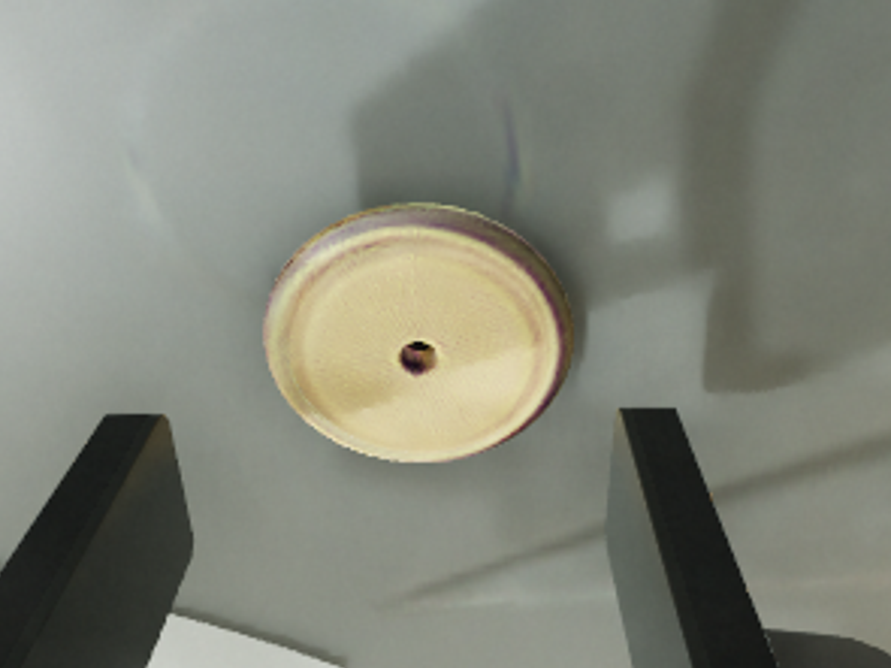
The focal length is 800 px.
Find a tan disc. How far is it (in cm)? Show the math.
Pixel: (502, 285)
Edges: (263, 332), (573, 332)
Size in pixels = 573 - 263 = 310 px
Physical size ≈ 4.1 cm
Distance from the camera = focal length · physical size / size in pixels = 800 · 4.1 / 310 = 10.6 cm
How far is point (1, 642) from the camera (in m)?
0.063
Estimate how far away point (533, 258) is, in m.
0.100
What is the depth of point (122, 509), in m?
0.080
